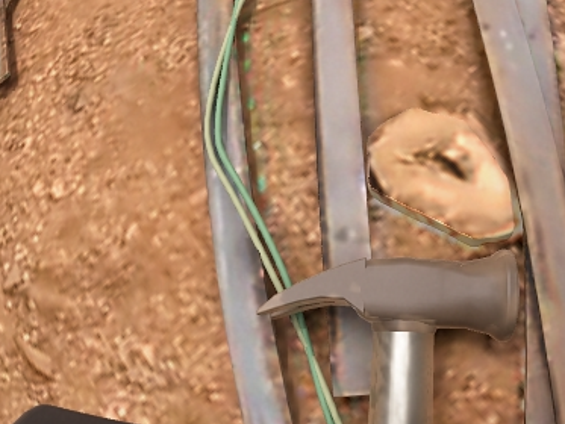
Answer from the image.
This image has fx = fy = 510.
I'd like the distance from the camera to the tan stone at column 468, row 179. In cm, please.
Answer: about 17.8 centimeters
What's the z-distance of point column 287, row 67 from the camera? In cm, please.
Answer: about 22.2 centimeters
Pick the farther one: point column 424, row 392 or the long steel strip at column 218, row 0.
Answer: the long steel strip at column 218, row 0
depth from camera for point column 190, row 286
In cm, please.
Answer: about 20.7 centimeters
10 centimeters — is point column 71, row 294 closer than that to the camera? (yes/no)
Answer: no
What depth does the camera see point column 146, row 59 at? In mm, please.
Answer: about 244 millimeters
